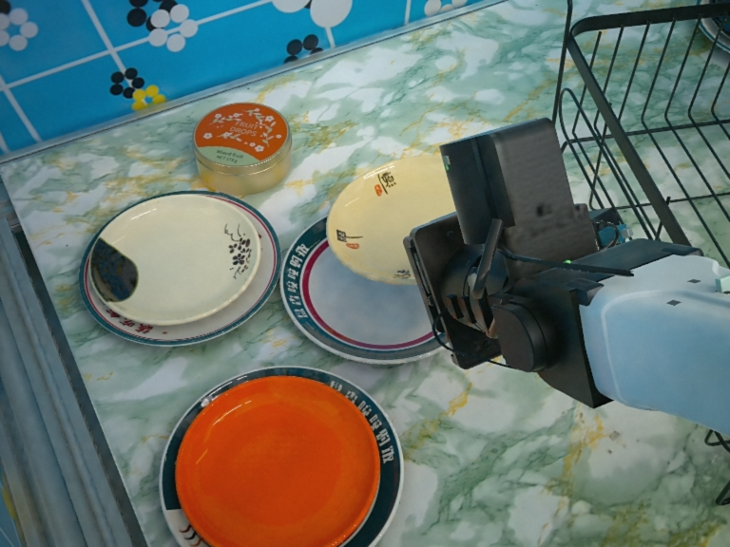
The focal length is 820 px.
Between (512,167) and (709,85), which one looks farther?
(709,85)

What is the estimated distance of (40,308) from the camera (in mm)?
748

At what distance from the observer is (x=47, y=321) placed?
746mm

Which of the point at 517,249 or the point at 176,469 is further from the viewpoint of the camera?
the point at 176,469

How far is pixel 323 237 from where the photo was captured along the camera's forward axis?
766 millimetres

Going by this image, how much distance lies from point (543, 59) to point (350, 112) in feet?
0.804

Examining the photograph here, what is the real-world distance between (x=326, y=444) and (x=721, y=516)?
301mm

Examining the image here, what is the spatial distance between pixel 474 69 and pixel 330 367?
434 mm

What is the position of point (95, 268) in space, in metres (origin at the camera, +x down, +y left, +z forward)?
(-0.005, 0.238, 0.725)

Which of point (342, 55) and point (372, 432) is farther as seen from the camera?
point (342, 55)

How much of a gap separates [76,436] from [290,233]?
0.868ft

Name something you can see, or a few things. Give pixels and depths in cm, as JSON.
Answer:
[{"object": "black wire dish rack", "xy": [674, 12], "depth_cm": 75.9}, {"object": "cream plate", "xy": [141, 277], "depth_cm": 73.6}, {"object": "orange plate", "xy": [310, 488], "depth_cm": 61.1}]

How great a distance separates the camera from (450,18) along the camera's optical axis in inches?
39.77

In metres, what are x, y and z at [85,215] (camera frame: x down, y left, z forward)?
(-0.057, 0.272, 0.799)

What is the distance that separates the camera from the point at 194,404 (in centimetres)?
64.5

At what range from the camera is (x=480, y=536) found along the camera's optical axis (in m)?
0.602

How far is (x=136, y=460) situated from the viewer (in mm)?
637

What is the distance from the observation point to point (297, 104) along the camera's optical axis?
905mm
